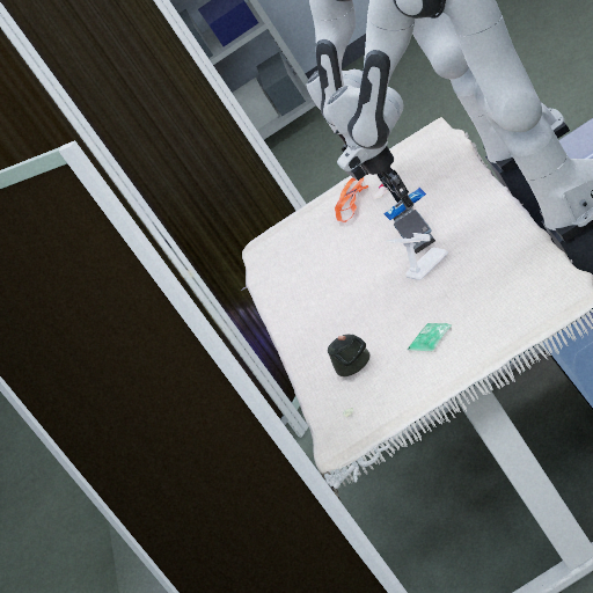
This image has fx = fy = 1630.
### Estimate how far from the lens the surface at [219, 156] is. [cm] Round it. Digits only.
515

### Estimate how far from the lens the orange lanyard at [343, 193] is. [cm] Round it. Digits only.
469

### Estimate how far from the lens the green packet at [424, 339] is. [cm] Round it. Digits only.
379

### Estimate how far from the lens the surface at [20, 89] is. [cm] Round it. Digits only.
464

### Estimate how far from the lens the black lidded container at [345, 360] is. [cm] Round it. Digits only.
385

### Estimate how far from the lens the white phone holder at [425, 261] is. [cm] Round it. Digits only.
409

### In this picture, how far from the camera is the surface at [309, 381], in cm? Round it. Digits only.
396

